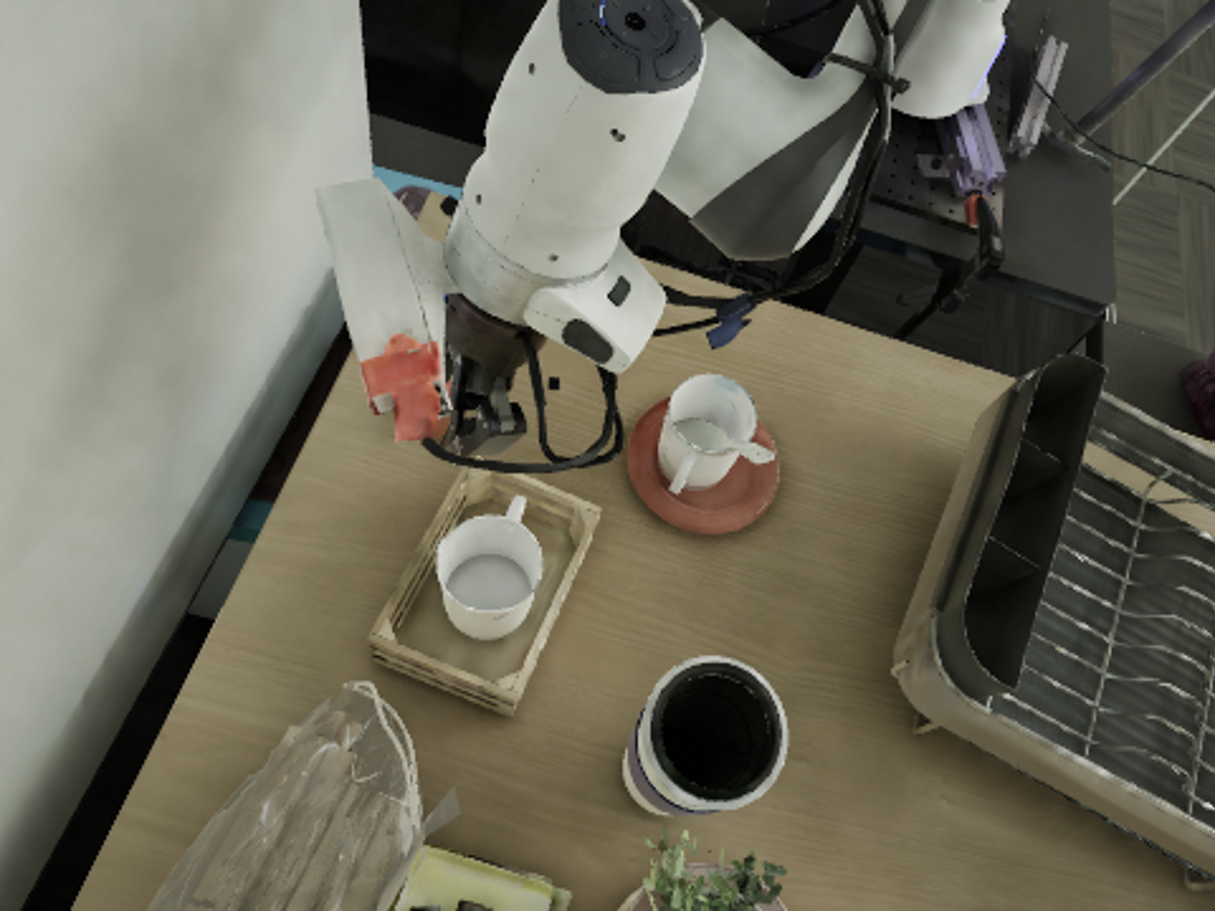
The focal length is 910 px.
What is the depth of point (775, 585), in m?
0.772
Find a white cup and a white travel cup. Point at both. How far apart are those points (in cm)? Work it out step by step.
White cup: pixel (484, 580), depth ≈ 70.4 cm
White travel cup: pixel (692, 735), depth ≈ 68.8 cm
Offset across the image ≈ 19.7 cm
Depth offset = 70.4 - 68.8 = 1.6 cm
Straight-line distance = sqrt(offset across the image^2 + depth offset^2) = sqrt(19.7^2 + 1.6^2) = 19.8 cm
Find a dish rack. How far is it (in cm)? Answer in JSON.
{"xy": [1158, 459], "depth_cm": 81.3}
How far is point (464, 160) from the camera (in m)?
1.168
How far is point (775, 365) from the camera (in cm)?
87.5
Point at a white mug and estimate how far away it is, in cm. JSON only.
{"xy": [717, 390], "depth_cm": 77.0}
